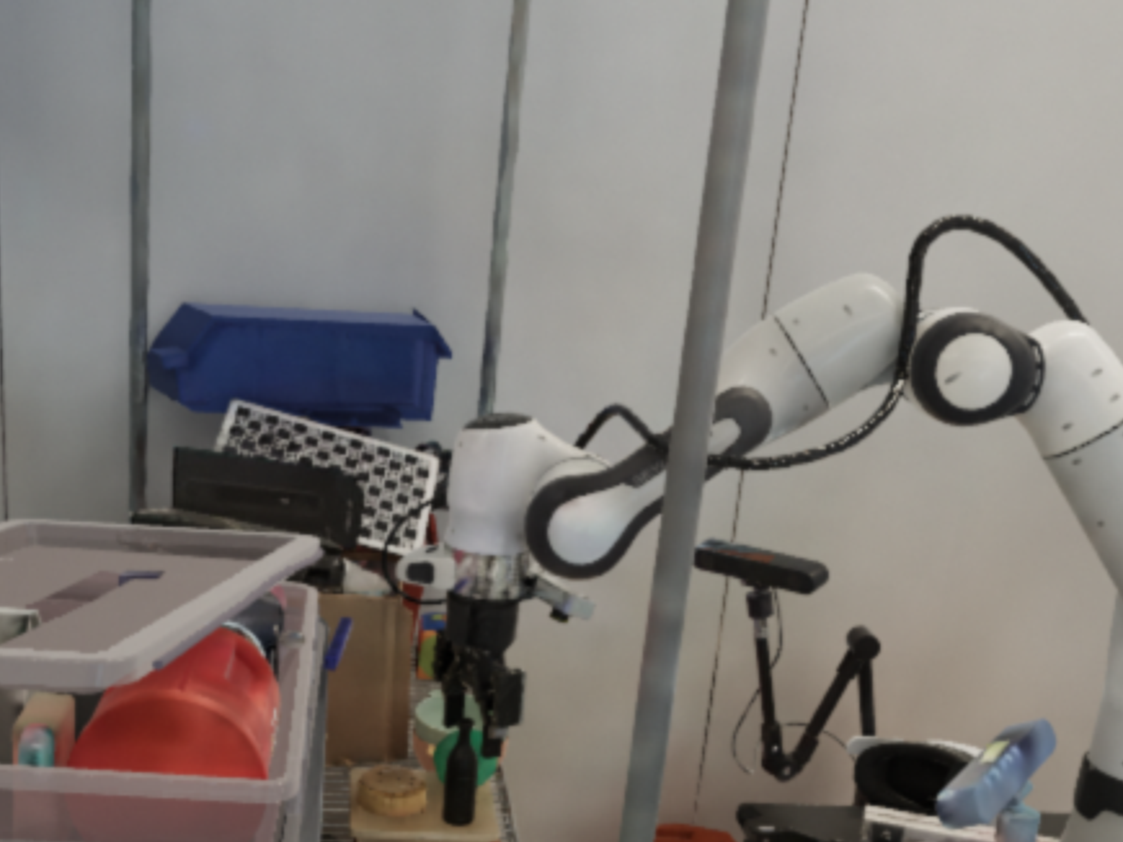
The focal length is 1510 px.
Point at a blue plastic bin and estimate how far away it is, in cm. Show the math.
Position in the image: (365, 365)
Opposite edges: (298, 415), (300, 307)
Apparent span = √((300 - 298)² + (415 - 307)²) = 108 px
True span ≈ 15.4 cm
Depth = focal length × true span / apparent span = 1510 × 15.4 / 108 = 215.3 cm
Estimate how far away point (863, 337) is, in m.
1.423
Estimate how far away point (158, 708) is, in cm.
107.5
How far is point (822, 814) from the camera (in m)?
1.831
